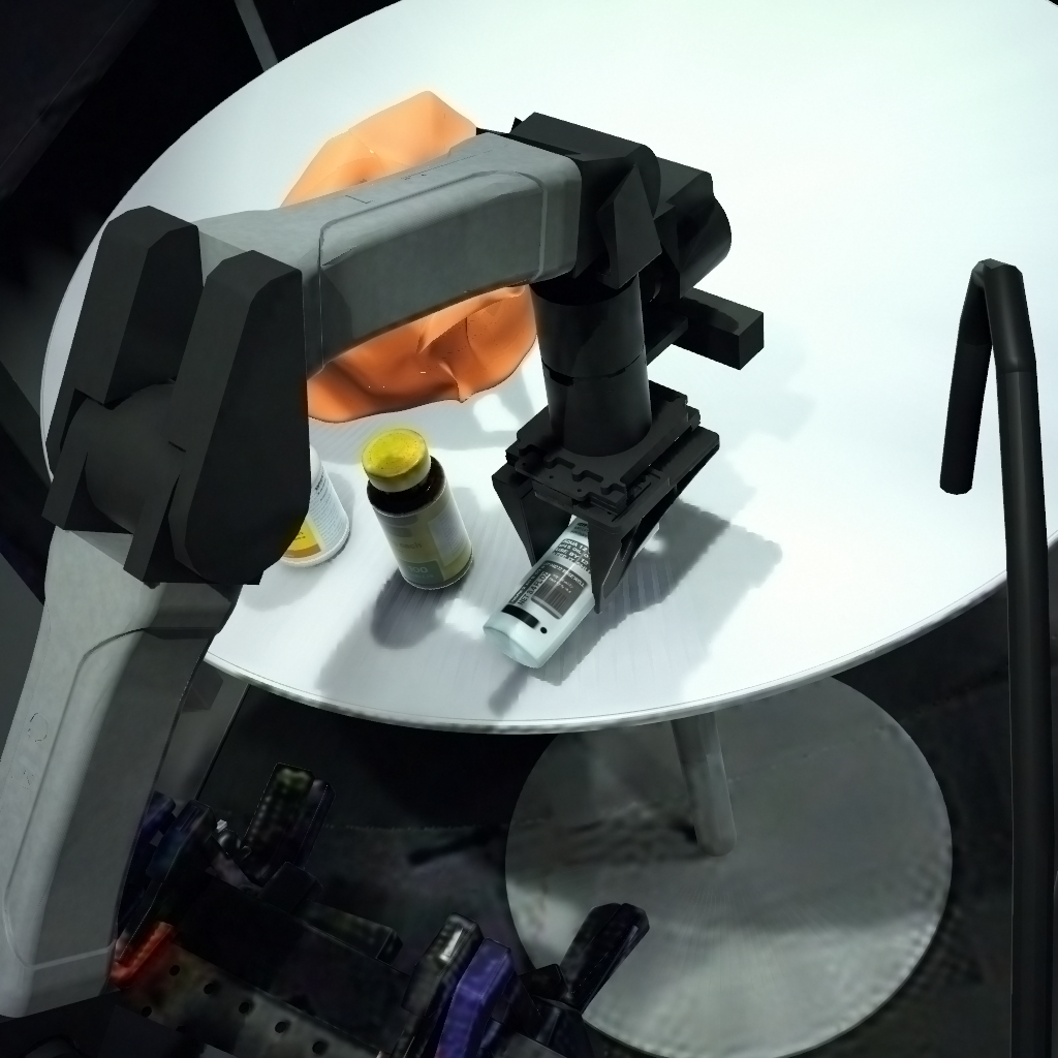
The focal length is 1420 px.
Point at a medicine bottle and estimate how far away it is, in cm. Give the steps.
Position in the image: (433, 524)
Edges: (387, 541), (459, 511)
Apparent span = sqrt((459 - 387)^2 + (541 - 511)^2) = 78 px
Actual span ≈ 4.9 cm
Distance = focal length * actual span / apparent span = 1420 * 4.9 / 78 = 89.2 cm
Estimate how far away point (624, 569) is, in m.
0.836
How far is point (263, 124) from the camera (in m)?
1.321
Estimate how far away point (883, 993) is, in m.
1.727
